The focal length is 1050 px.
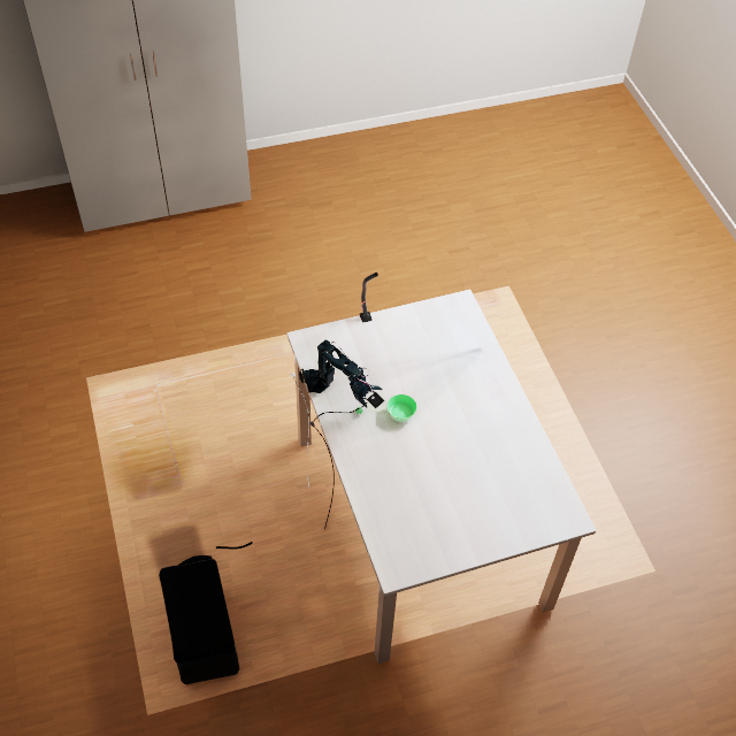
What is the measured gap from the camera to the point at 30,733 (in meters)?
3.982

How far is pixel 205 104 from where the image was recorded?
5116 mm

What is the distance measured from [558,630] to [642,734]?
0.500 meters

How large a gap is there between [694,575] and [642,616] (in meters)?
0.314

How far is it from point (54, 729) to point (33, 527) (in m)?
0.895

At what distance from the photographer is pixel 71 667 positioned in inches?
163.02

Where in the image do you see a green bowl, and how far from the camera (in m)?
(399, 404), 4.056 m

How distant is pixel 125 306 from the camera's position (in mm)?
5274

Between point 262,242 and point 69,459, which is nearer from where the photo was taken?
point 69,459

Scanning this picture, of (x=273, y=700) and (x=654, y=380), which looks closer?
(x=273, y=700)

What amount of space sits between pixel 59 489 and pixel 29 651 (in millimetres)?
743

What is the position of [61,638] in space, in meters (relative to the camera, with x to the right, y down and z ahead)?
(-1.225, 1.082, 4.211)

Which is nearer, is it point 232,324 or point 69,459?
point 69,459

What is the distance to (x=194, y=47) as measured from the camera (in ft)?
15.925

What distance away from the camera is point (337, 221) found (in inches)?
223.53

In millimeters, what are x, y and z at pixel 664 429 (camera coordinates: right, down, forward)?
(1379, 286, 4906)

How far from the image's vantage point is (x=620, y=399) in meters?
5.005

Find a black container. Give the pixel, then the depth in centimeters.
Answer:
[196,590], 406.9 centimeters

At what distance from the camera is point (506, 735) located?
4.024 meters
